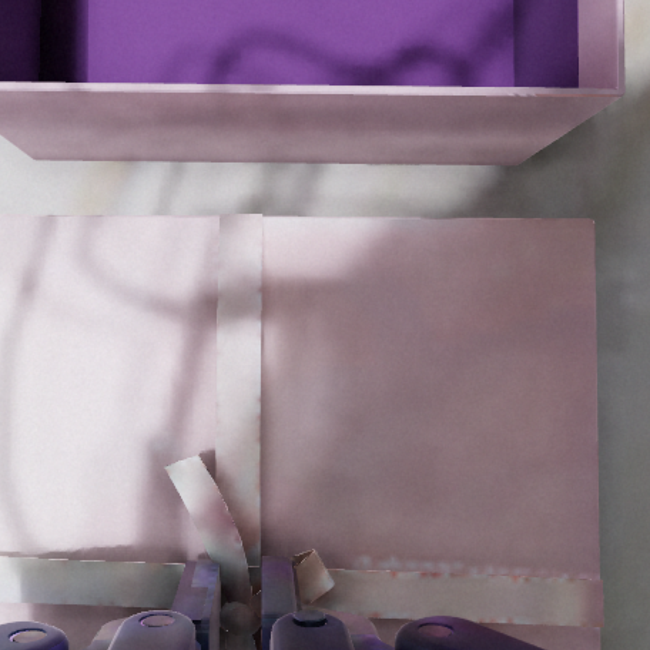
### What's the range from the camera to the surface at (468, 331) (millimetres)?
176 millimetres

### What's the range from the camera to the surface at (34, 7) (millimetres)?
219 millimetres

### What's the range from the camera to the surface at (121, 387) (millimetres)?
170 millimetres

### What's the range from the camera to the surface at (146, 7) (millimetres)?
227 millimetres

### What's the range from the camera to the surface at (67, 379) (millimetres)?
169 millimetres

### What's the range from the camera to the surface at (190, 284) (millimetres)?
172 millimetres

